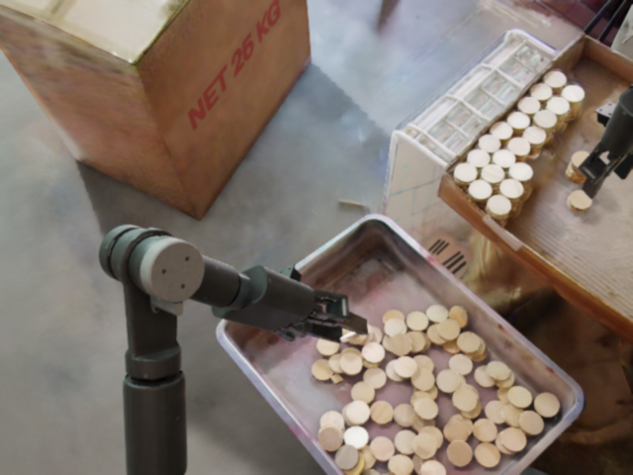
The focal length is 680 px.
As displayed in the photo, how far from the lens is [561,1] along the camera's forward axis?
205.8 centimetres

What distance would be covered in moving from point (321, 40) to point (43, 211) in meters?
0.956

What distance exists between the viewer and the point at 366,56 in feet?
6.660

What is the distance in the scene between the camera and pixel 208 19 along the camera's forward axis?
4.624 feet

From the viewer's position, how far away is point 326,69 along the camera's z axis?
2.015 metres

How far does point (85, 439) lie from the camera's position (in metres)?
1.564

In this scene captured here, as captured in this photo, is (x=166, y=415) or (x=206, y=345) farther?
(x=206, y=345)

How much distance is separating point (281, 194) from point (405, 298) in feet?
2.622

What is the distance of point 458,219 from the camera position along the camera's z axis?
4.277 ft

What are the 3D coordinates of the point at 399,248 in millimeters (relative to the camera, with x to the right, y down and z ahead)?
(136, 19, 1113)

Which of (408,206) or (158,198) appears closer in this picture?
(408,206)

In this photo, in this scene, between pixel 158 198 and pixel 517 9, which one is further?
pixel 517 9

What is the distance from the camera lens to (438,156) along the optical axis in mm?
1166

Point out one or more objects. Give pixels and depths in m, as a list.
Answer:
- wooden disc [456,361]: 1.027 m

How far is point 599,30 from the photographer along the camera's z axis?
2.002 m

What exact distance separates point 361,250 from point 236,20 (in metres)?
0.685

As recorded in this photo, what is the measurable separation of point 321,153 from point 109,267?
4.231 feet

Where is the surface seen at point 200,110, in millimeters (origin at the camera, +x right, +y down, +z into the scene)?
(-266, -291, 1548)
